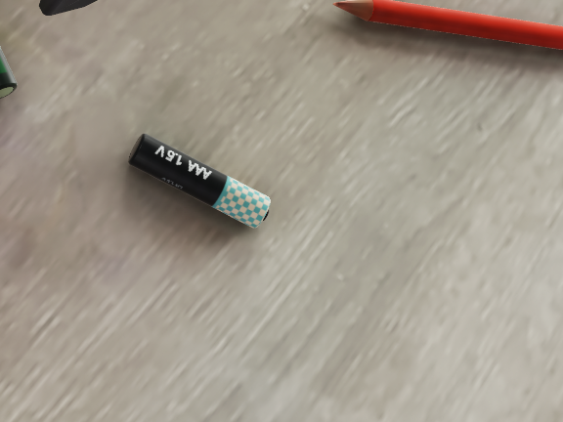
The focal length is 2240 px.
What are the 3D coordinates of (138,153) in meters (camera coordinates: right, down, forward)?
(-0.042, -0.017, 0.652)

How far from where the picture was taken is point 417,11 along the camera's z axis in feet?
2.351

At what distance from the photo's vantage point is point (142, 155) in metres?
0.652

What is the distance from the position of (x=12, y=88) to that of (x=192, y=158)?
5.6 centimetres

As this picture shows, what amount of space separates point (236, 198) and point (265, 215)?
0.034ft

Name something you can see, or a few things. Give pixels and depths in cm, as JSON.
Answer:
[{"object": "red pencil", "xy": [444, 20], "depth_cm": 72.0}]

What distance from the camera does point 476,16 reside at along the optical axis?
726 mm

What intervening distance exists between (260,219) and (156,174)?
0.109 ft

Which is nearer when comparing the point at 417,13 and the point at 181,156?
the point at 181,156

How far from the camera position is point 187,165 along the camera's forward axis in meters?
0.655

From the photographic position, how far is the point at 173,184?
0.657 metres

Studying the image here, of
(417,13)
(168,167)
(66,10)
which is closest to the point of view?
(66,10)

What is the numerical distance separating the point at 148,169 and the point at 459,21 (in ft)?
0.418

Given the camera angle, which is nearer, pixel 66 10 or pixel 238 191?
pixel 66 10

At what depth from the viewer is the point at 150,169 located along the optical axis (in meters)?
0.654

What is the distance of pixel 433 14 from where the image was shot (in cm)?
71.9

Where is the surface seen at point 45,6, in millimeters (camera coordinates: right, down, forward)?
(-62, -54, 590)

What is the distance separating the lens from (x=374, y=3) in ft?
2.332
